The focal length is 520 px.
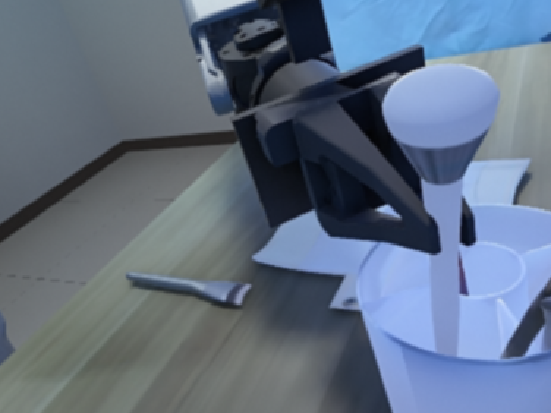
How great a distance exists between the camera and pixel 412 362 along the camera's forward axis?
0.755 feet

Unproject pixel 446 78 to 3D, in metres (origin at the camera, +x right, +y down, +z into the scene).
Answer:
(0.050, -0.038, 0.149)

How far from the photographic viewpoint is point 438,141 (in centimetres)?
14.5

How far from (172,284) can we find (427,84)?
1.314 ft

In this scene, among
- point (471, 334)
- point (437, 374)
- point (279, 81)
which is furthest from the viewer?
point (279, 81)

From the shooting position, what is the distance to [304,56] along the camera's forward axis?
25.1cm

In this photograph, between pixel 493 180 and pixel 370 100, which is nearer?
pixel 370 100

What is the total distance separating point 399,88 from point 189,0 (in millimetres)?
266

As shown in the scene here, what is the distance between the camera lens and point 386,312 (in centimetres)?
26.3

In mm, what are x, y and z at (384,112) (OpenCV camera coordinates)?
(33, -29, 154)

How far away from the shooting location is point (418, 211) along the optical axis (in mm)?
183

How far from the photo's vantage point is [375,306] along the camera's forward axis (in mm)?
260

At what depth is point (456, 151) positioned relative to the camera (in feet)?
0.489

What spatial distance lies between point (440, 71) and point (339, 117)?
0.066 meters

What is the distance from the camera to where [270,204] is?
268 millimetres

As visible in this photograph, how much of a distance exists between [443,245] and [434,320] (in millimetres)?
52

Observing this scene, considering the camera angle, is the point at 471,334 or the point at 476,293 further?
the point at 476,293
